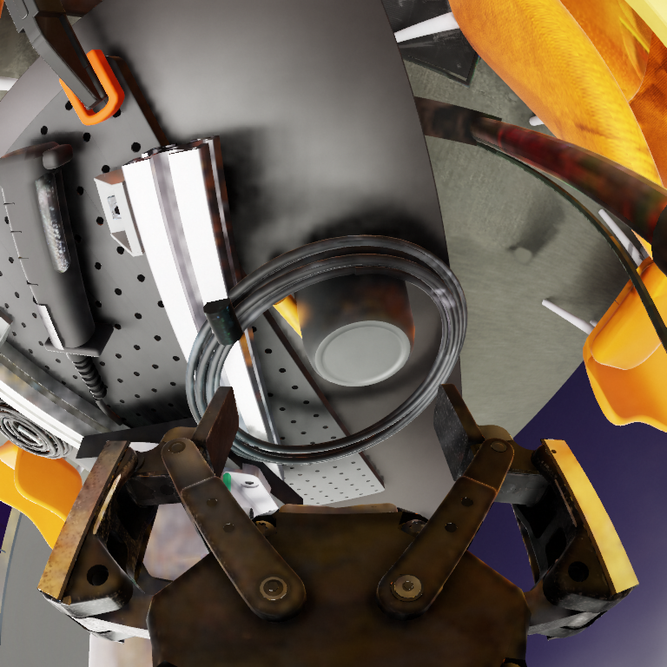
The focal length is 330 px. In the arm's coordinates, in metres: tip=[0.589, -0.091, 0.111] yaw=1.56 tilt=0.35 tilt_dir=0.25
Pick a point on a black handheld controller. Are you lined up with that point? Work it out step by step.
Black handheld controller: at (33, 185)
Where the gripper would land: (331, 336)
Offset right in the image: about -0.160 m
Offset up in the image: about 0.102 m
Image right, in the arm's axes = (cos(yaw), sin(yaw)) = (cos(1.56), sin(1.56)) = (0.011, 1.000)
Image up, in the arm's axes = (-sin(yaw), cos(yaw)) = (-1.000, 0.011)
Move = offset right * image right + offset up * image up = -0.160 * (0.011, 1.000) + 0.102 * (-1.000, 0.011) = (-0.104, -0.159) m
Target = tip + move = (0.589, -0.091) + (-0.104, -0.159) = (0.485, -0.250) m
Distance to move = sqrt((-0.104)^2 + (-0.159)^2) = 0.190 m
Lined up (within 0.02 m)? 0.190 >= 0.02, so no
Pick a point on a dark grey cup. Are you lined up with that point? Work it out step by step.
Dark grey cup: at (354, 349)
Where the gripper would land: (331, 336)
Offset right in the image: about 0.014 m
Offset up in the image: about -0.013 m
Image right, in the arm's axes = (cos(yaw), sin(yaw)) = (cos(1.56), sin(1.56)) = (0.011, 1.000)
Image up, in the arm's axes = (-sin(yaw), cos(yaw)) = (-1.000, 0.011)
Move = offset right * image right + offset up * image up = 0.014 * (0.011, 1.000) + (-0.013) * (-1.000, 0.011) = (0.013, 0.014) m
Target = tip + move = (0.589, -0.091) + (0.013, 0.014) = (0.602, -0.077) m
Distance to move = sqrt(0.013^2 + 0.014^2) = 0.019 m
Lined up (within 0.02 m)? 0.019 < 0.02, so yes
